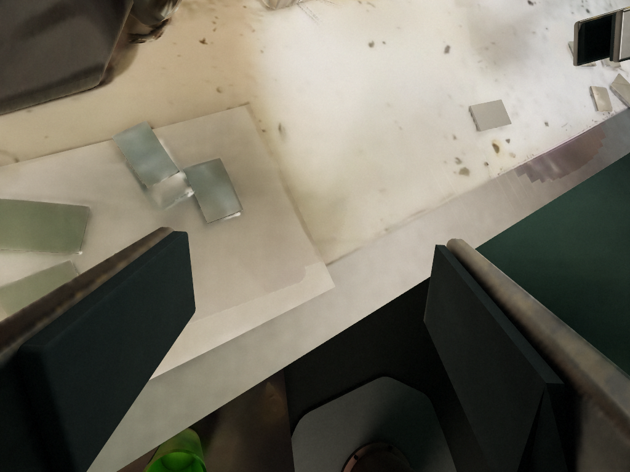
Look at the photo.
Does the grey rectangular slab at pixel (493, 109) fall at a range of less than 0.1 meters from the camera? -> No
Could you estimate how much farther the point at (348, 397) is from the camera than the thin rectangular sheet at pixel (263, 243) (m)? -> 0.718
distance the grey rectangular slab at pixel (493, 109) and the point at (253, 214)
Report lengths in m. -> 0.205
